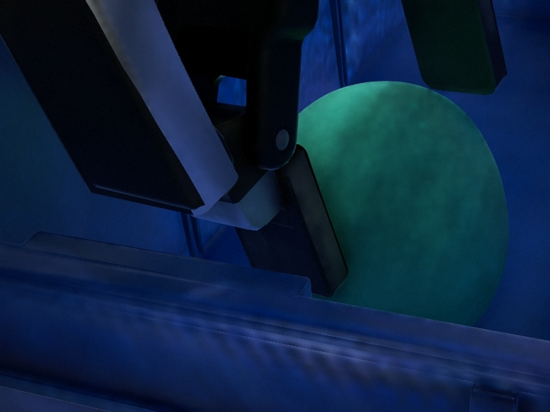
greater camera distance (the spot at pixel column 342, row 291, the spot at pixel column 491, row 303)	spot at pixel column 491, row 303
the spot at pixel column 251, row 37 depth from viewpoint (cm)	19.2
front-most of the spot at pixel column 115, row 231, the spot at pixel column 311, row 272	spot at pixel column 311, row 272
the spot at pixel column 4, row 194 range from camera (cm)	22.3
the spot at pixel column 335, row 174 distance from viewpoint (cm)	23.1
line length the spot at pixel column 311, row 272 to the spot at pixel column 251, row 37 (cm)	5.6
